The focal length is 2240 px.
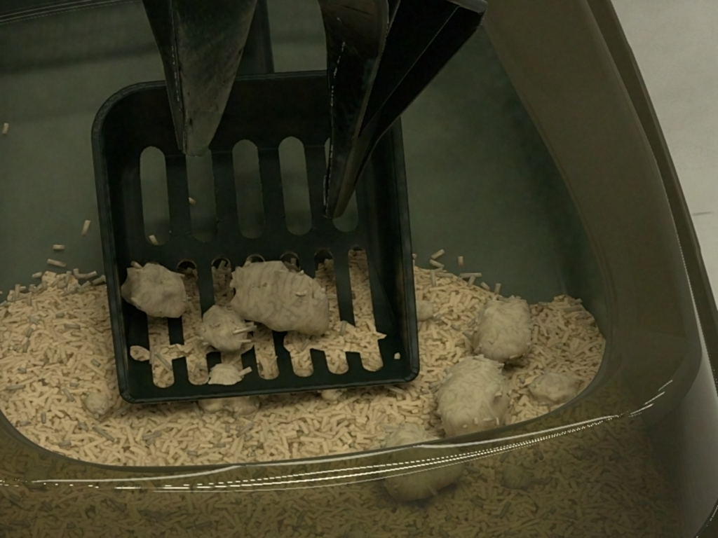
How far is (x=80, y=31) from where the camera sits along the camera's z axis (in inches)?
33.37

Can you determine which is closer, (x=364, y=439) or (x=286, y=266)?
(x=364, y=439)

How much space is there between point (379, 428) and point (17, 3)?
0.246 meters

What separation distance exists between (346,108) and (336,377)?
0.355 ft

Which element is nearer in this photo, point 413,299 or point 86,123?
point 413,299

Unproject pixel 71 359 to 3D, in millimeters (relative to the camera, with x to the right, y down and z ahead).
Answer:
(-94, 29, 733)

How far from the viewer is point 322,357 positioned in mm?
732

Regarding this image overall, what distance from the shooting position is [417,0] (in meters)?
0.659

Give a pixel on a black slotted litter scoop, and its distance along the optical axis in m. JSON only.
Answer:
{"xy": [120, 140], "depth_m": 0.760}

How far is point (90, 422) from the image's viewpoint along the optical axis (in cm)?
71.6

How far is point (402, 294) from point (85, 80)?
0.168 metres

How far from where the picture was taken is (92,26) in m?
0.850

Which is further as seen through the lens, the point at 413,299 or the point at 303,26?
the point at 303,26

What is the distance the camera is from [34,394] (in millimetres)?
719

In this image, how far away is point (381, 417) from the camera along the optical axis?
71.5 centimetres

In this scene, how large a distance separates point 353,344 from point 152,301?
0.067 meters

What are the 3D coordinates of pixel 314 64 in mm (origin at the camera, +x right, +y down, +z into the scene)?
(-17, -77, 840)

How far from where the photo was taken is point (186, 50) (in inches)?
26.57
